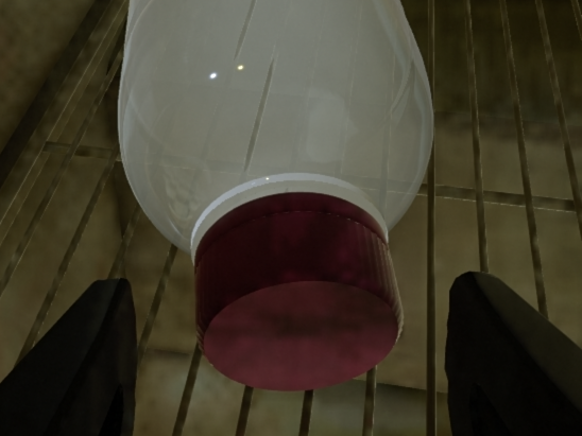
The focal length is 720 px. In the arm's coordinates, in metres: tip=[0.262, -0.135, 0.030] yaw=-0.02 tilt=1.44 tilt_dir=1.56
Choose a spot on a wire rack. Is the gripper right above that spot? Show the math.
Wire rack: at (499, 197)
Going straight down, the gripper lands at: (286, 375)
Offset right in the image ≈ 0.054 m
Offset up in the image ≈ 0.058 m
Image right, in the arm's axes = (cos(yaw), sin(yaw)) = (cos(-0.02), sin(-0.02)) = (1.000, -0.020)
Image up, in the arm's axes = (-sin(yaw), cos(yaw)) = (0.020, 1.000)
Move = offset right * image right + offset up * image up = 0.054 * (1.000, -0.020) + 0.058 * (0.020, 1.000) = (0.055, 0.057) m
Target = tip + move = (0.262, -0.135) + (0.055, 0.057) = (0.317, -0.078) m
Length of the move = sqrt(0.055^2 + 0.057^2) = 0.079 m
Lined up (within 0.02 m)? 0.079 >= 0.02, so no
